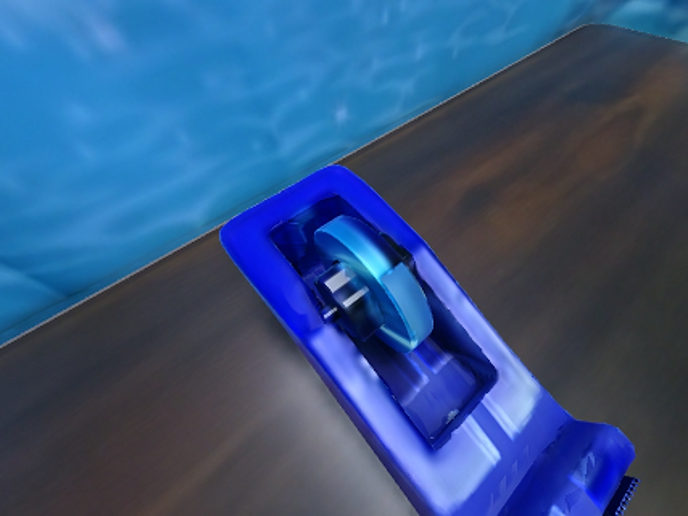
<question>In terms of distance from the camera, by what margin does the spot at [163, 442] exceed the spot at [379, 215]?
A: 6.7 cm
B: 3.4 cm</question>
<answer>B</answer>
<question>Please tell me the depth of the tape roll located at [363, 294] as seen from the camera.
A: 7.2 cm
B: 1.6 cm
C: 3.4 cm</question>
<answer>A</answer>
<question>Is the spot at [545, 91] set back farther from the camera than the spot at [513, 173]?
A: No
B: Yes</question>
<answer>B</answer>
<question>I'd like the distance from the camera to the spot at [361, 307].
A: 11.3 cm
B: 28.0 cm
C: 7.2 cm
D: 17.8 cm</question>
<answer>C</answer>
